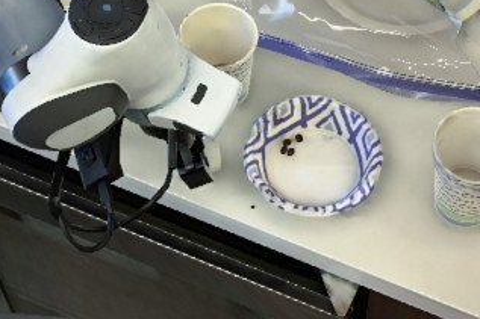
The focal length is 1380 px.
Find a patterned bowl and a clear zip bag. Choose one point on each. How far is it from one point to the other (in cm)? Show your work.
Patterned bowl: at (305, 180), depth: about 155.2 cm
Clear zip bag: at (368, 17), depth: about 157.3 cm
Difference in the image plane: about 20.0 cm
Depth difference = 157.3 - 155.2 = 2.1 cm
Distance = sqrt(difference in the image plane^2 + depth difference^2) = sqrt(20.0^2 + 2.1^2) = 20.1 cm
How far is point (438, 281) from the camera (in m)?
1.473
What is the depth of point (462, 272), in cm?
147.5
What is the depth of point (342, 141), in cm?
157.0
